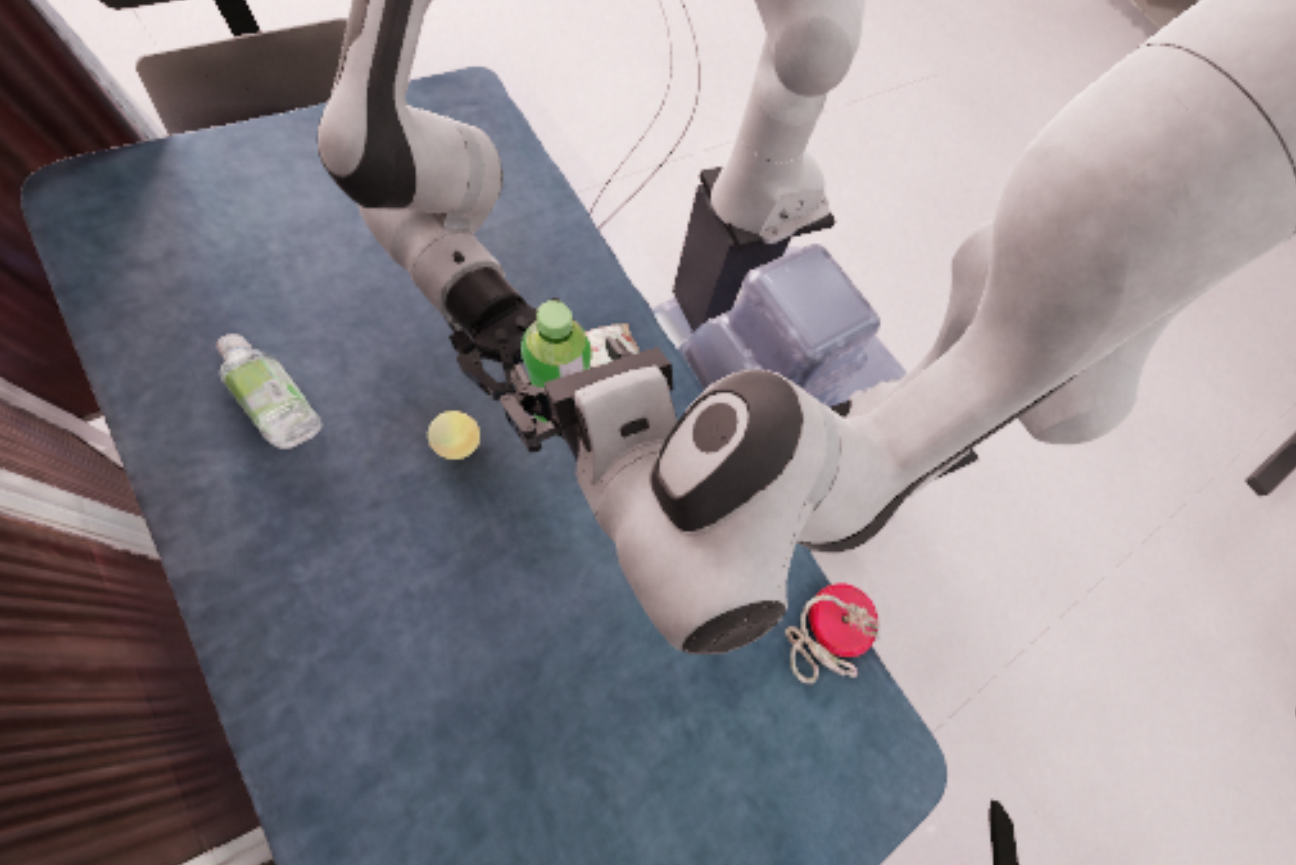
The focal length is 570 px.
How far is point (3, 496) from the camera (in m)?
0.685
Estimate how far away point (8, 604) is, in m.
0.634
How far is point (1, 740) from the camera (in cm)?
54.7
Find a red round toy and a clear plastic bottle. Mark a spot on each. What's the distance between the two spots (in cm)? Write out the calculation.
Red round toy: at (825, 632), depth ≈ 77.1 cm
Clear plastic bottle: at (257, 391), depth ≈ 69.7 cm
Offset across the image ≈ 78.3 cm
Depth offset = 77.1 - 69.7 = 7.4 cm
Straight-line distance = √(offset across the image² + depth offset²) = √(78.3² + 7.4²) = 78.6 cm
